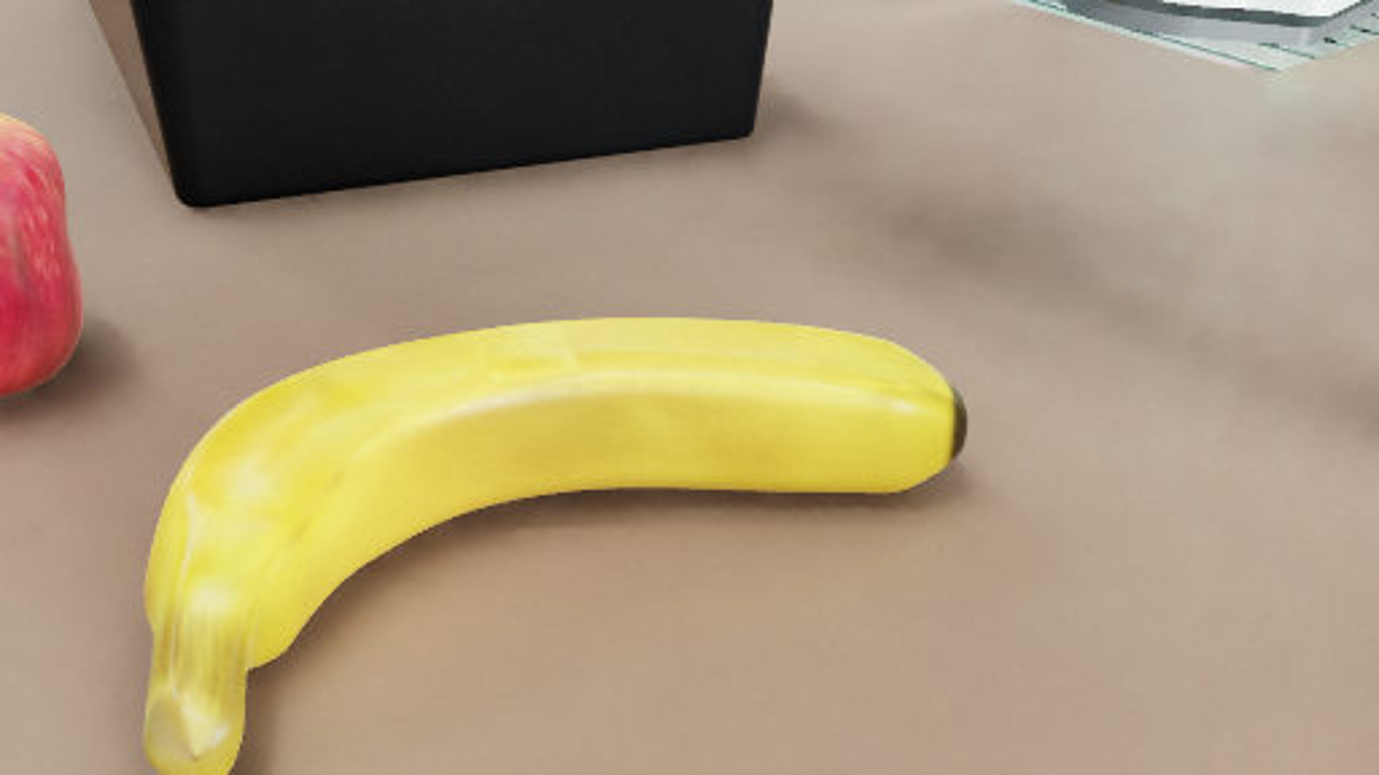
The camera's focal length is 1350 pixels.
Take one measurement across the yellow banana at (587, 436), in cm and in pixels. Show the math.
Physical span ≈ 16.5 cm
Edges: (148, 621), (840, 331)
Span in pixels = √((840 - 148)² + (621 - 331)²) = 750 px
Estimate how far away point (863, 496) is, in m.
0.33
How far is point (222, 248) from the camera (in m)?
0.44
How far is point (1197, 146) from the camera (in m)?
0.57
